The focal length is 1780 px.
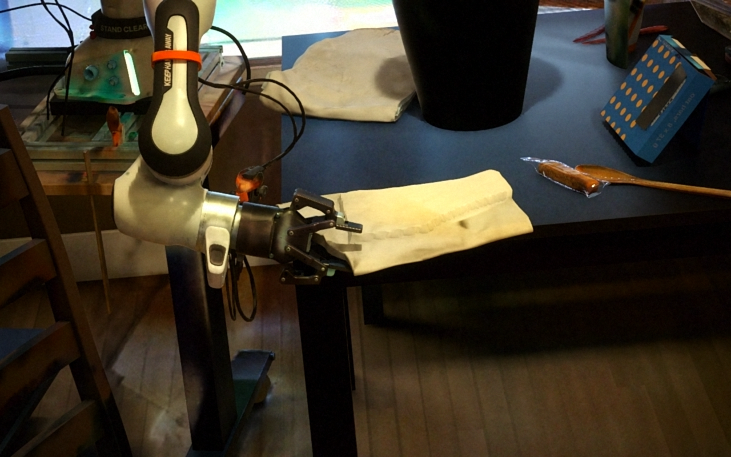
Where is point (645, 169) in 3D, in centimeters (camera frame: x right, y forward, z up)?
(43.0, 273.7, 9.1)

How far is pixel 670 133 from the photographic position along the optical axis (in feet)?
8.944

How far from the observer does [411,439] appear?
3.503 meters

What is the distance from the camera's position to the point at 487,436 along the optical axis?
3.493 meters

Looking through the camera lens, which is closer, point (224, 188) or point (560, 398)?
point (560, 398)

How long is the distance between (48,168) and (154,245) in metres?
1.295

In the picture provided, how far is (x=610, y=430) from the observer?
3478 mm

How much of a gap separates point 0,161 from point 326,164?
0.647 m

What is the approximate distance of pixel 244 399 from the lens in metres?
3.521

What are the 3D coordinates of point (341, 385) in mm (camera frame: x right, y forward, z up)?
(-38, 2758, -244)

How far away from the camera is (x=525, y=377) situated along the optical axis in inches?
145.14

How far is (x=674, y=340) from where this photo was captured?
3782 millimetres

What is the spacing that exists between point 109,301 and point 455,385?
95.5cm

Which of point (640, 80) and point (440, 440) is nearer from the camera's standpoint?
point (640, 80)

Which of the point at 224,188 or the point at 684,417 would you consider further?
the point at 224,188

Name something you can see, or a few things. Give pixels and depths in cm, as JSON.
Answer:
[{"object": "dark chair", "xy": [85, 427], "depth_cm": 249.8}, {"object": "wooden spoon", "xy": [619, 178], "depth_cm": 269.9}, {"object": "brown snack packet", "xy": [548, 169], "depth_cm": 271.6}, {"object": "white cloth", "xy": [402, 232], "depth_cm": 255.6}, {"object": "blue polka-dot box", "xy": [665, 88], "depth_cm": 275.7}, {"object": "green pouch", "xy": [614, 40], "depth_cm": 313.1}]

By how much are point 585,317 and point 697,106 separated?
1188 mm

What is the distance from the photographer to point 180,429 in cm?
360.5
